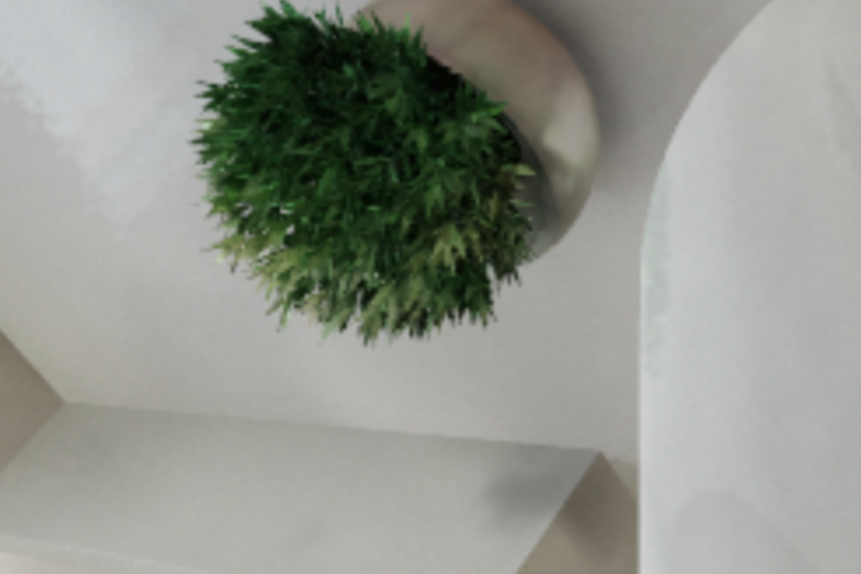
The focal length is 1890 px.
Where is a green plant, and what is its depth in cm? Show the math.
Position in the image: (407, 96)
Opposite edges: (210, 185), (598, 142)
Apparent size = √((598 - 210)² + (185 - 142)²) = 390 px
Actual size ≈ 13.0 cm
Distance = focal length · actual size / apparent size = 1890 · 13.0 / 390 = 63.0 cm
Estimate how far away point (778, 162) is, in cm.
13.0
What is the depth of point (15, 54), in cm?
84.9
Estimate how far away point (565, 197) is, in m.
0.639
